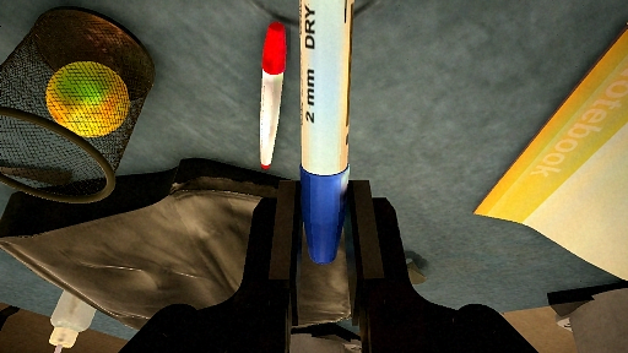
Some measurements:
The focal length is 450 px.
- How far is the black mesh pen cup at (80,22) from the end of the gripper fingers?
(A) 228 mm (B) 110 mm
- A
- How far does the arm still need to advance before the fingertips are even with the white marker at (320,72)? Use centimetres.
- 0.7 cm.
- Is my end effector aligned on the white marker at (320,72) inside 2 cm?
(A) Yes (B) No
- B
